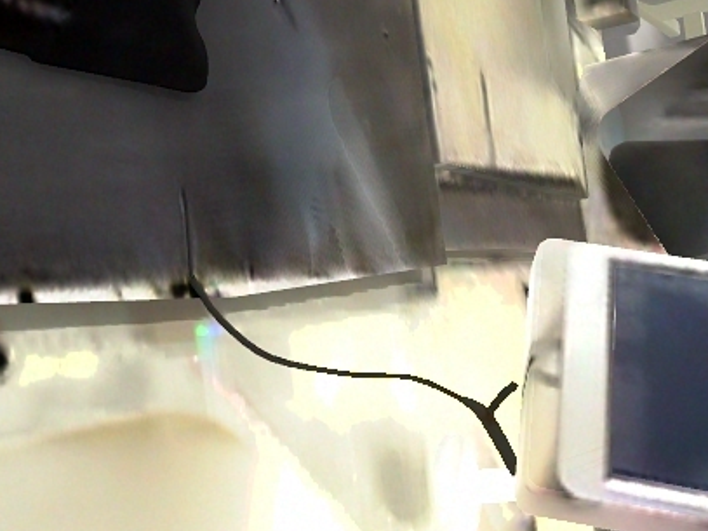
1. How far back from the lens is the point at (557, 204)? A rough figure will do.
39 in
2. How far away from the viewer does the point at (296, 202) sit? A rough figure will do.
25 in
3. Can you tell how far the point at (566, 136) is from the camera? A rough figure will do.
40 in
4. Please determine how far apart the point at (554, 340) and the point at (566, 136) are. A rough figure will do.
14 in
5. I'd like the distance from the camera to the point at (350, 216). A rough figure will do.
27 in
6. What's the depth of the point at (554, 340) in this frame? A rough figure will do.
26 in
